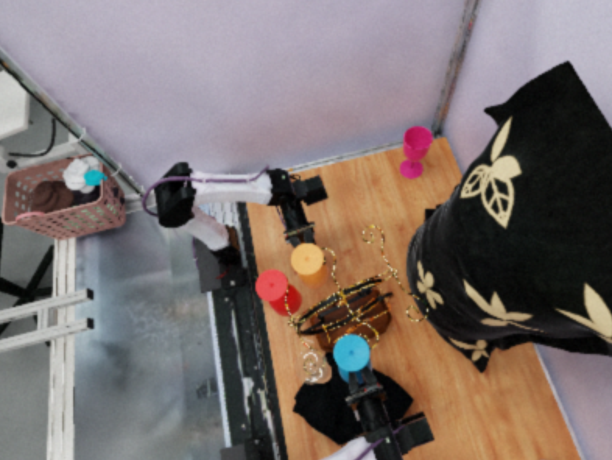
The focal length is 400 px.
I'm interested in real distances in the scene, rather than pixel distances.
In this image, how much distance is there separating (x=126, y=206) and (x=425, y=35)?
106.2 cm

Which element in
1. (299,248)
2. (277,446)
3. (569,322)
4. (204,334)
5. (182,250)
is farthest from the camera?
(182,250)

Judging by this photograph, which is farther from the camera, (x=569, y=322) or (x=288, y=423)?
(x=288, y=423)

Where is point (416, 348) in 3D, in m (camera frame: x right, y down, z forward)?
(0.307, 0.327, 1.064)

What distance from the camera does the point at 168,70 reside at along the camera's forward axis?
3.198 ft

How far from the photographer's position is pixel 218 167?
1349mm

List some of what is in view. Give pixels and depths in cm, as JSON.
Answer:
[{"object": "pink basket", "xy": [56, 164], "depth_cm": 123.8}, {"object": "wine glass rack", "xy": [368, 304], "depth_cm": 106.9}, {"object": "pink wine glass", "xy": [413, 152], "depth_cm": 114.2}, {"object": "black pillow", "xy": [562, 191], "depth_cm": 55.6}, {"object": "red wine glass", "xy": [270, 287], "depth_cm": 91.9}]

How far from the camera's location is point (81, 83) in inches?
37.69

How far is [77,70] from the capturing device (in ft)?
3.040

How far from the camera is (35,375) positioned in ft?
6.432

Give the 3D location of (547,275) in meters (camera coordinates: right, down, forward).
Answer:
(0.352, 0.066, 0.555)

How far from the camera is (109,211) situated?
1.234 meters

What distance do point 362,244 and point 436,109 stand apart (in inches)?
20.11

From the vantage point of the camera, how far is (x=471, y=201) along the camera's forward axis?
673mm

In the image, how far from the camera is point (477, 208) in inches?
25.89

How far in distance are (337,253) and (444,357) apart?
424 mm

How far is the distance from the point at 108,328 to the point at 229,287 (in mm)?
379

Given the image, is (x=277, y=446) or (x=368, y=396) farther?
(x=277, y=446)
